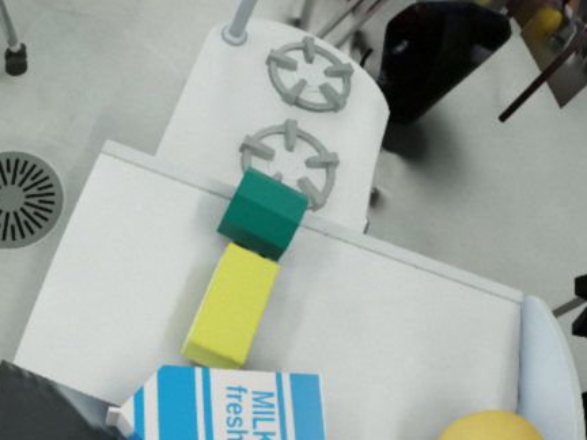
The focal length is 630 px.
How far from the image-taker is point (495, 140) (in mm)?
1705

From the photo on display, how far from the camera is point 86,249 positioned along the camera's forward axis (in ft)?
1.058

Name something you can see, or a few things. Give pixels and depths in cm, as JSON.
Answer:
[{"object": "yellow block", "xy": [220, 325], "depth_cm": 29.9}]

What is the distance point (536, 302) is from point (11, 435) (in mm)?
323

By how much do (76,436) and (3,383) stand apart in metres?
0.044

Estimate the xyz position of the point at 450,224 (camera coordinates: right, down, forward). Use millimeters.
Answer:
(385, 12, 1504)

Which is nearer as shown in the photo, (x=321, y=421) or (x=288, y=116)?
(x=321, y=421)

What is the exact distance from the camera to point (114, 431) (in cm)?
28.4

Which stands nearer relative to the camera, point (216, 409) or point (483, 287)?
point (216, 409)

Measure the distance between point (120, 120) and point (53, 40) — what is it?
0.279 meters

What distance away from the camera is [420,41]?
1313mm

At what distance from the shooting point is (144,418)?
0.255m

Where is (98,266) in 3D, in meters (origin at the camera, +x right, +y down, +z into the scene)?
(-0.103, 0.025, 0.321)

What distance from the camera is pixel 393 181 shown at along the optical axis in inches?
59.30

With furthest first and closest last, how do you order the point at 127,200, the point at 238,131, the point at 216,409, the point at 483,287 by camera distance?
1. the point at 238,131
2. the point at 483,287
3. the point at 127,200
4. the point at 216,409

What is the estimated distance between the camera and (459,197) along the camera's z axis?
1.556 meters

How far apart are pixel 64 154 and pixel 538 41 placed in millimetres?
1546

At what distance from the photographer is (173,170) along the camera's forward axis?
0.361m
